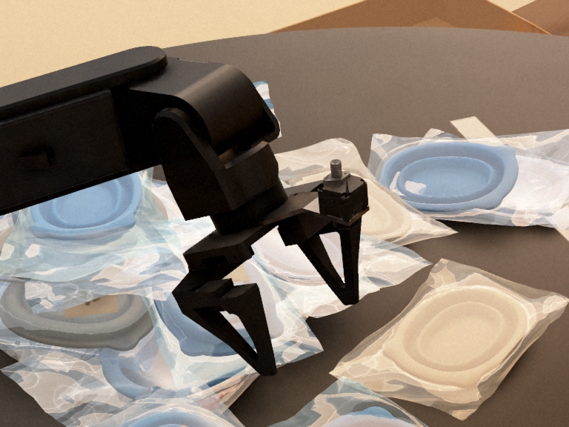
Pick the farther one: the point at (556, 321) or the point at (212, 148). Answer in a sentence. My answer is the point at (556, 321).
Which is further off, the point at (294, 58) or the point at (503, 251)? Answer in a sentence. The more distant is the point at (294, 58).
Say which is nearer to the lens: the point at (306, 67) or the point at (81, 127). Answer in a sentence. The point at (81, 127) is closer to the camera.
